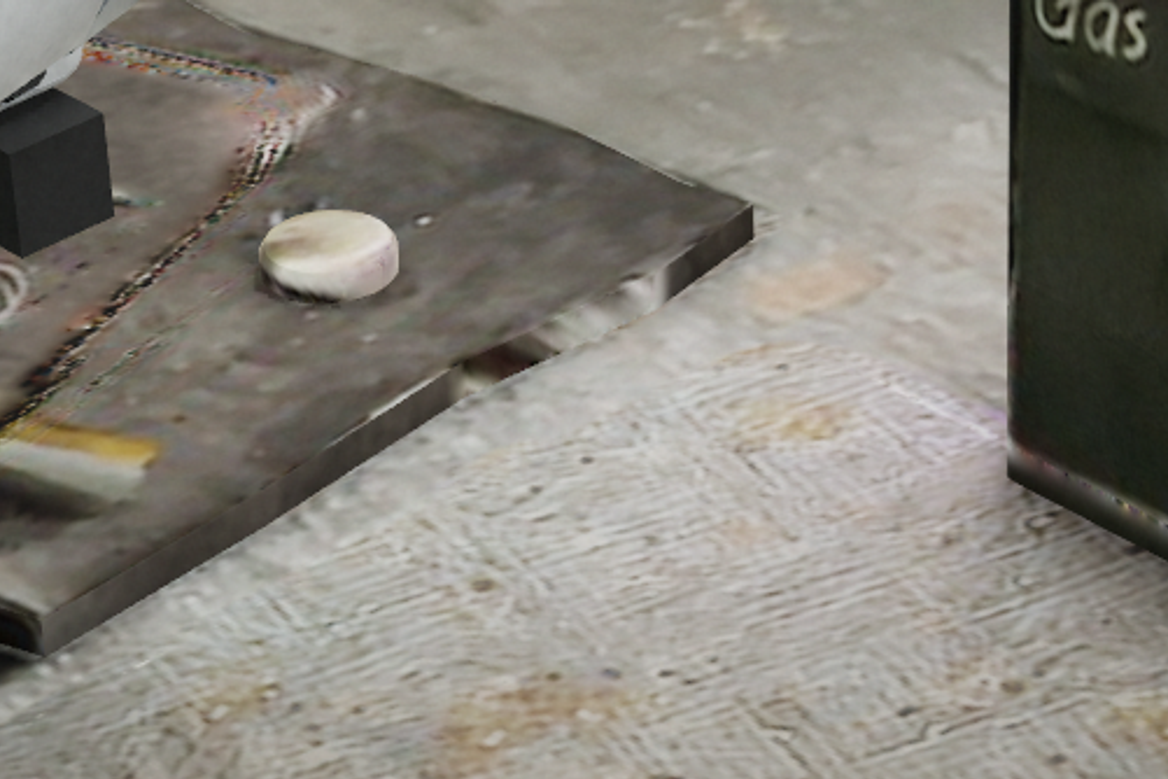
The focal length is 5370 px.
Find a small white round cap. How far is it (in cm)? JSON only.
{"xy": [339, 264], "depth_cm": 157.0}
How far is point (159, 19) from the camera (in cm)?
173.2
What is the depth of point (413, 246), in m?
1.599
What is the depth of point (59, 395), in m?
1.539
